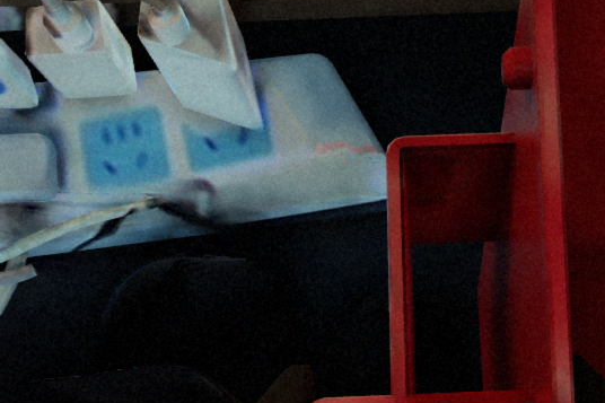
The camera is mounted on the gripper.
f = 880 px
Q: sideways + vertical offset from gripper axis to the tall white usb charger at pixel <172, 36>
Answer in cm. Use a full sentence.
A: The alignment correction needed for the tall white usb charger at pixel <172, 36> in the tool frame is 8.4 centimeters left and 2.5 centimeters down.
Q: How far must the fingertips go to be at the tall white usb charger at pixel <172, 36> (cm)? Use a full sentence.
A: Distance from the claw tips to the tall white usb charger at pixel <172, 36> is estimated at 22.2 centimeters.
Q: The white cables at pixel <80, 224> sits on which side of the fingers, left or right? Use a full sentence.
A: From the hand's current position, the white cables at pixel <80, 224> is to the left.
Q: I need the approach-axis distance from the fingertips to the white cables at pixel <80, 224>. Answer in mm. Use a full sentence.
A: Looking down the gripper's axis, the fingertips are behind the white cables at pixel <80, 224> by 203 millimeters.
